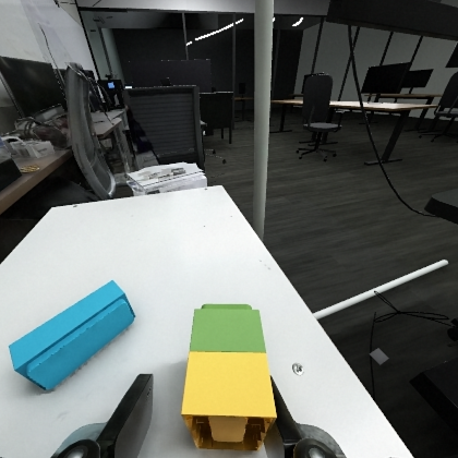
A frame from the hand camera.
As viewed from the wrist camera, by how much is the blue toy block @ [62, 333] above or below the gripper's line?
Answer:
2.0 cm up.
Alignment to the surface at [341, 5], two components please: lateral and vertical.
Answer:
14.8 cm right, 34.3 cm up.
how far is the surface at [75, 246] away from the gripper tips
Answer:
22.5 cm.
